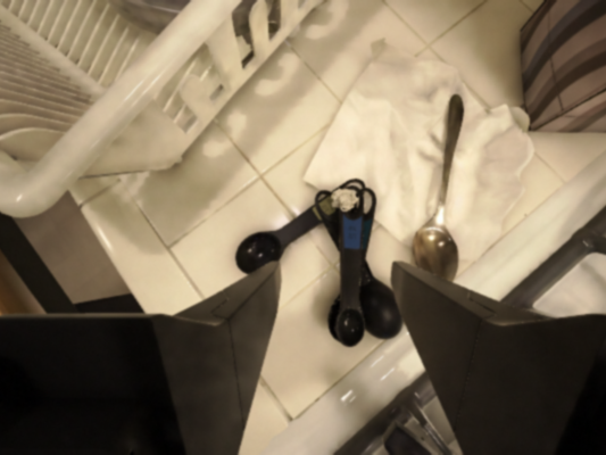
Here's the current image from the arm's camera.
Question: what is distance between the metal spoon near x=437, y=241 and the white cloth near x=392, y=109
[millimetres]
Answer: 134

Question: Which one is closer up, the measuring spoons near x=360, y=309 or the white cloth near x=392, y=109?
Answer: measuring spoons

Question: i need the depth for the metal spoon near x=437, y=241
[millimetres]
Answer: 223

